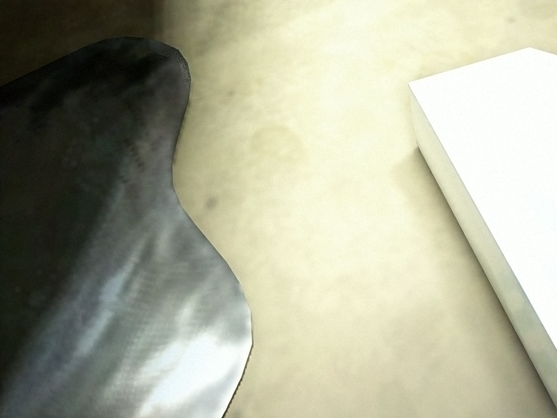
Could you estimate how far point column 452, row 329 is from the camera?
Approximately 123 millimetres
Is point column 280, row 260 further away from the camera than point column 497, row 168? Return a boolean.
True
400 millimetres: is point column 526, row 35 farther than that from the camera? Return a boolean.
False
